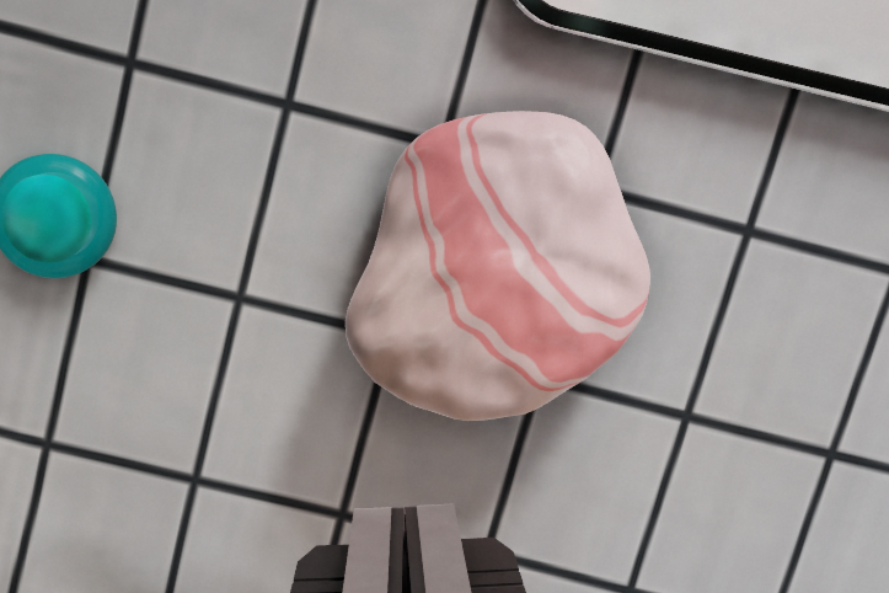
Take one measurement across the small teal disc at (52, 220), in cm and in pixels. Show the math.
Actual size ≈ 2.9 cm
Endpoints: (52, 154), (52, 277)
Apparent size = 277 - 154 = 123 px
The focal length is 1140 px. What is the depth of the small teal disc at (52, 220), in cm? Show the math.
Distance = focal length · actual size / apparent size = 1140 · 2.9 / 123 = 26.9 cm
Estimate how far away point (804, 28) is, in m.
0.261
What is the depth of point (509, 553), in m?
0.146
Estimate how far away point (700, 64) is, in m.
0.266
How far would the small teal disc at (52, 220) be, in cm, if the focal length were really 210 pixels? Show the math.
Distance = focal length · actual size / apparent size = 210 · 2.9 / 123 = 5.0 cm
